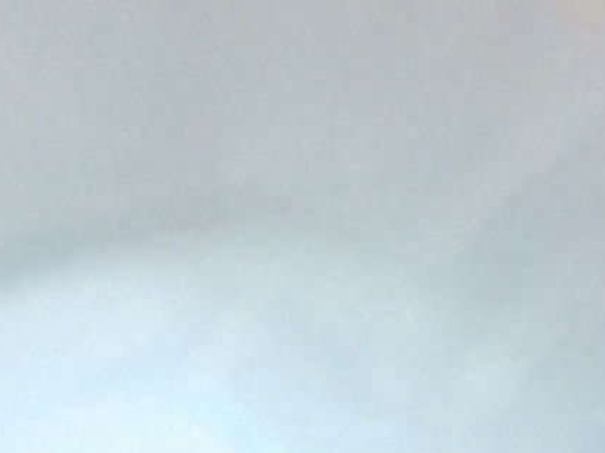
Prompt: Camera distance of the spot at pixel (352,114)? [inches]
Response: 2.9 inches

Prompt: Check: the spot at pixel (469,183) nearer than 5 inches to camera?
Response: yes

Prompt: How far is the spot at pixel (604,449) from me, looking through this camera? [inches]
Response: 2.6 inches

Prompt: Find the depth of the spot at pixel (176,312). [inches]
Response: 3.3 inches

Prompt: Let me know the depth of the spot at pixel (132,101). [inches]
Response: 2.9 inches

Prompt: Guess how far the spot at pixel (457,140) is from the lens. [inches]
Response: 2.8 inches

